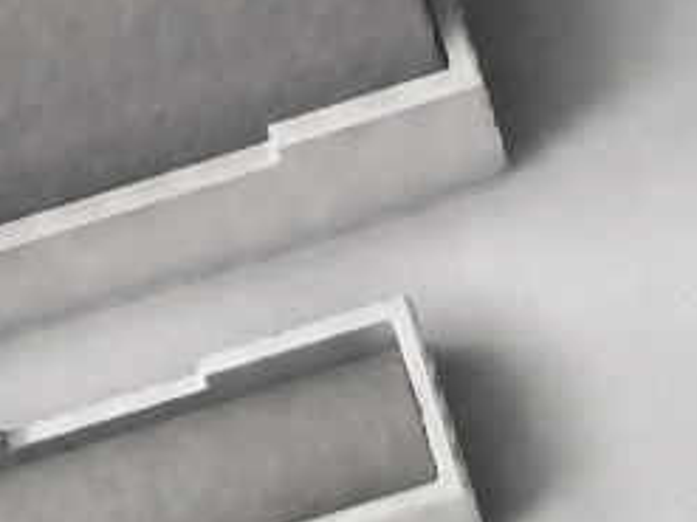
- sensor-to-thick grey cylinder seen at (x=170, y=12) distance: 51 cm
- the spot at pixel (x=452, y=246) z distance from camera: 53 cm
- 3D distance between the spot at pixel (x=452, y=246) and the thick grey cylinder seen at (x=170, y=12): 4 cm
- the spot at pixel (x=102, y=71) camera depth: 51 cm
